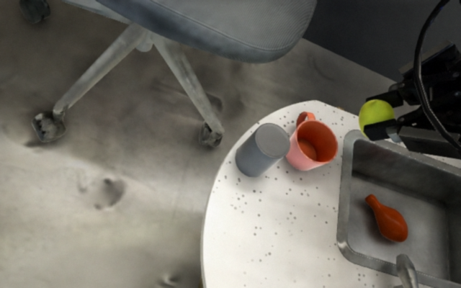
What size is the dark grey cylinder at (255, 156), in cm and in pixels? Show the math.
Physical size ~ 7.3 cm
Opposite edges: (241, 172), (283, 129)
Size in the image = sqrt((283 - 241)**2 + (172 - 129)**2) = 60 px
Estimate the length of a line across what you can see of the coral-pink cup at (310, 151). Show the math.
Physical size ~ 6.3 cm
Opposite edges: (304, 170), (322, 122)
Size in the image = sqrt((322 - 304)**2 + (170 - 122)**2) = 51 px
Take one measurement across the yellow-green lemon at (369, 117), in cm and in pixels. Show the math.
Physical size ~ 3.9 cm
Opposite edges: (359, 125), (388, 104)
Size in the image = sqrt((388 - 359)**2 + (125 - 104)**2) = 36 px
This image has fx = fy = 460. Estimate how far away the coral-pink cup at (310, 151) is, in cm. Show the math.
Distance from the camera = focal length * physical size / size in the image = 460 * 6.3 / 51 = 56.8 cm
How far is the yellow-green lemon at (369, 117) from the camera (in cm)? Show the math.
Distance from the camera = focal length * physical size / size in the image = 460 * 3.9 / 36 = 49.8 cm
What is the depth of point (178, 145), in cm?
115.6
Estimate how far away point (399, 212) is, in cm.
65.8
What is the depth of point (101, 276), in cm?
96.8
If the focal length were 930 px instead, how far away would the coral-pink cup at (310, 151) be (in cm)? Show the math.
Distance from the camera = focal length * physical size / size in the image = 930 * 6.3 / 51 = 114.9 cm
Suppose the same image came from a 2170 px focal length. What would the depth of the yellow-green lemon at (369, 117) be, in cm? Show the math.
Distance from the camera = focal length * physical size / size in the image = 2170 * 3.9 / 36 = 235.1 cm
